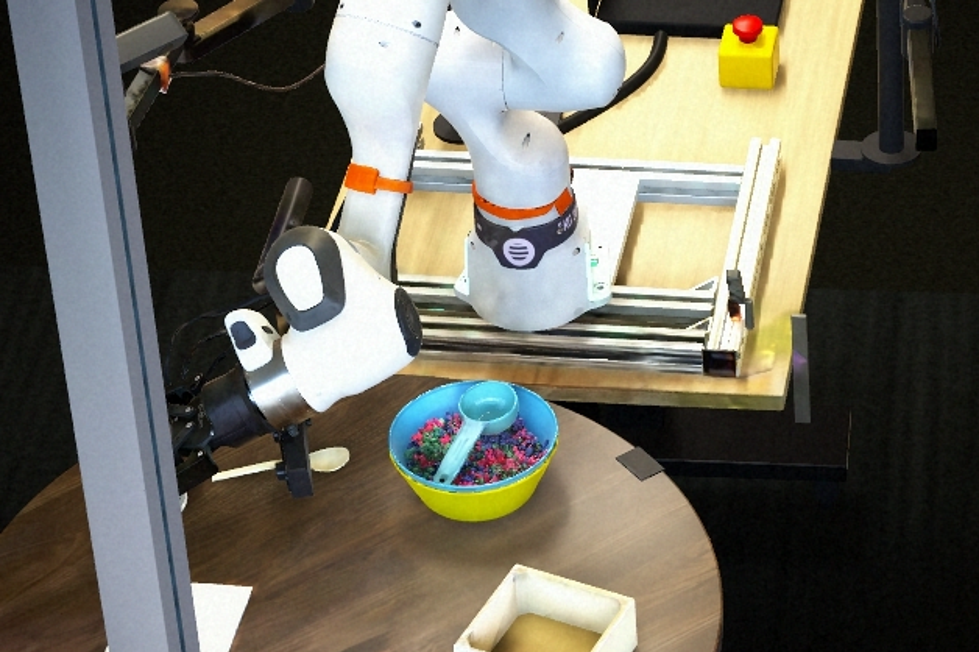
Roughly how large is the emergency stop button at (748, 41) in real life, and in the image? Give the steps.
Real size ≈ 9.3 cm
Edge pixels: (747, 88), (750, 15)
Apparent size = √((750 - 747)² + (88 - 15)²) = 73 px
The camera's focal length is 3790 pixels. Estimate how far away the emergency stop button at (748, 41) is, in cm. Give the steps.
Depth = focal length · real size / apparent size = 3790 · 9.3 / 73 = 482.8 cm
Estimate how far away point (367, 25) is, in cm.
382.6
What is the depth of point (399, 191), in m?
3.92
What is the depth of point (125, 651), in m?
2.68
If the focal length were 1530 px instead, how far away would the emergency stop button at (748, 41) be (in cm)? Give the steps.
Depth = focal length · real size / apparent size = 1530 · 9.3 / 73 = 194.9 cm
